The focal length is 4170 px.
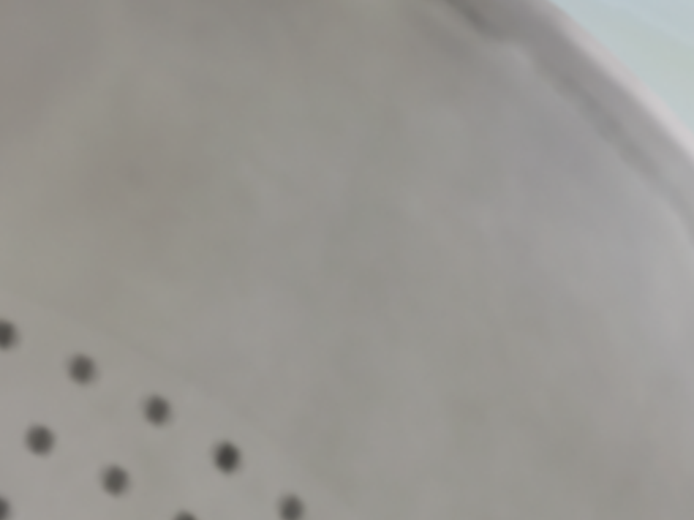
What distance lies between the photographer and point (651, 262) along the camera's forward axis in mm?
385

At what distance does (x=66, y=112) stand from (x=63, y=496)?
42 mm

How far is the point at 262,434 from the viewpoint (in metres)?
0.427

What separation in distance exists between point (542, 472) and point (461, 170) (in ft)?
0.099

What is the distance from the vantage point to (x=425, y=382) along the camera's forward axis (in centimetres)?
41.3

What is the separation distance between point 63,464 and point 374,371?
4.0 centimetres

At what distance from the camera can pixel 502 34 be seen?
0.395 m

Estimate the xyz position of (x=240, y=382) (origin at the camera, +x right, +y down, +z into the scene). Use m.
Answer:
(-0.011, 0.013, 0.428)

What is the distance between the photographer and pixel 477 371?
0.408 m

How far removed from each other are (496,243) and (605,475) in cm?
2.6

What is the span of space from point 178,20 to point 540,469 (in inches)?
2.30

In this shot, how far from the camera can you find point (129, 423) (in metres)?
0.435

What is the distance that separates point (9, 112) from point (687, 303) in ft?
0.272

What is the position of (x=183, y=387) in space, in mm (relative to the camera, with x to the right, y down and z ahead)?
(-17, 13, 431)

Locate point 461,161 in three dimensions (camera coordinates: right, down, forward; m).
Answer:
(0.011, -0.009, 0.403)

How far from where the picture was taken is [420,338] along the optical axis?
41.3 centimetres

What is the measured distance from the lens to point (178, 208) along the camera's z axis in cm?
42.6

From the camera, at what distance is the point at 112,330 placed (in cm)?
43.3
